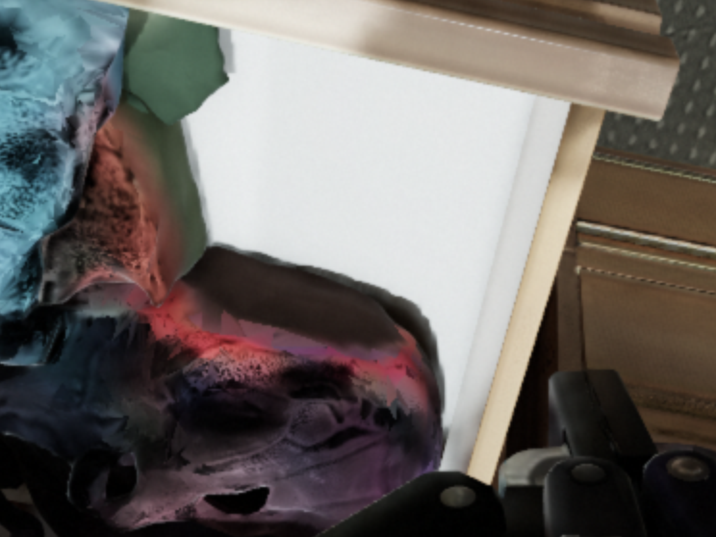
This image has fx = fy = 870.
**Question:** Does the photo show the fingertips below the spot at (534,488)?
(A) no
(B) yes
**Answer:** (A) no

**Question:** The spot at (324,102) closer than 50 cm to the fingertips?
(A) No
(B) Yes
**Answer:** (B) Yes

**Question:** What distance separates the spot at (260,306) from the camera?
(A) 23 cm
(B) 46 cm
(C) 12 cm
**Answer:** (B) 46 cm

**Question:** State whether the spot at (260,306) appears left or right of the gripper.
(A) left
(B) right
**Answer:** (A) left

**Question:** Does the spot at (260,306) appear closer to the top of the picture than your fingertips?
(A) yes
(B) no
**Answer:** (A) yes

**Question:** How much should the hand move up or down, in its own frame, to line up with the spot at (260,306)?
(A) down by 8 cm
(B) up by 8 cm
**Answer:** (A) down by 8 cm

